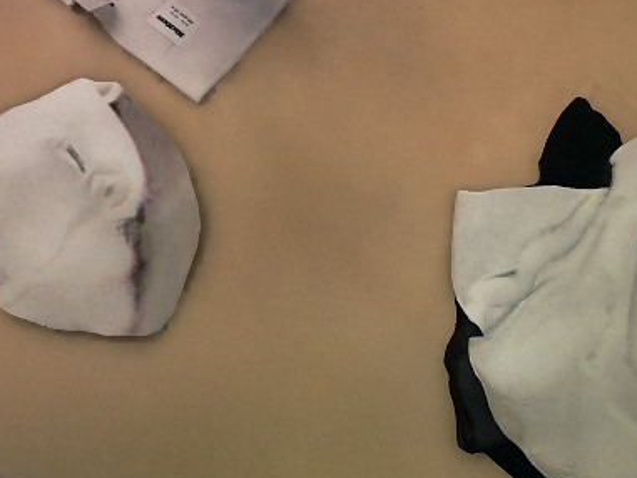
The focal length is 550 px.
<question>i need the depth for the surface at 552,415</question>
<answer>It's about 462 mm away.</answer>
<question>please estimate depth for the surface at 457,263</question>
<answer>About 528 mm from the camera.</answer>
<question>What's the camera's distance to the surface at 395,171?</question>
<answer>The camera is 535 mm from the surface at 395,171.</answer>
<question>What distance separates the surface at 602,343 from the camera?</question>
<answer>Approximately 454 mm.</answer>
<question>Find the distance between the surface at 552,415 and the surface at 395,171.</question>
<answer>I'd say 254 mm.</answer>
